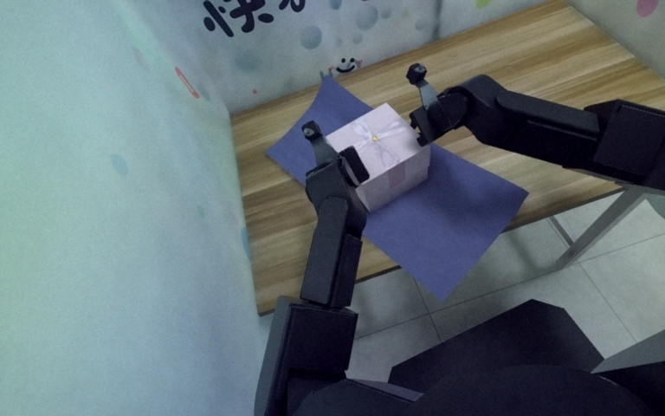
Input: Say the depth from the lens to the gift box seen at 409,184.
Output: around 731mm
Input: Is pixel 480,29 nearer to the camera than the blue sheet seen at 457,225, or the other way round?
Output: the blue sheet seen at 457,225
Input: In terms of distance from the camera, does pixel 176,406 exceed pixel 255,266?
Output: no
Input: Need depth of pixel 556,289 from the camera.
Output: around 1269mm
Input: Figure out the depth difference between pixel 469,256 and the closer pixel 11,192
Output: around 390mm
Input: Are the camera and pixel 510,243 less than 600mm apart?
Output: no
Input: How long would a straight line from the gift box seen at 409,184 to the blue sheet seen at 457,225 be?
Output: around 132mm
